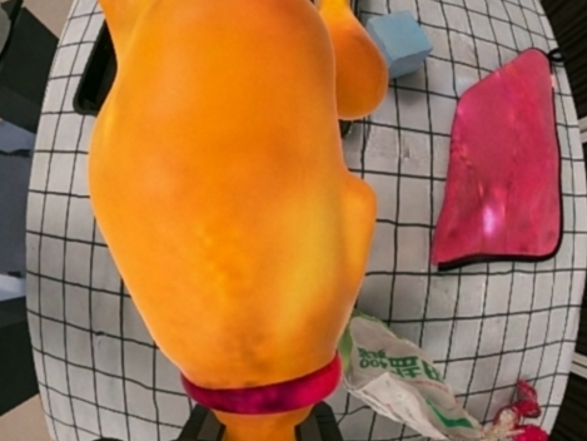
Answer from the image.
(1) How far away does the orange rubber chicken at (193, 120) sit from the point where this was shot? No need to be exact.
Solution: 0.05m
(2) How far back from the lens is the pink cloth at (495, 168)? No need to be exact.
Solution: 0.30m
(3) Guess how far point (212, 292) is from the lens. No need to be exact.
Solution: 0.06m
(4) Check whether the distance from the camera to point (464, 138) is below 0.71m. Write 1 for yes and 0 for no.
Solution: 1
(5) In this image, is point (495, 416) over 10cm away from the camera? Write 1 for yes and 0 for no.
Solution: 1
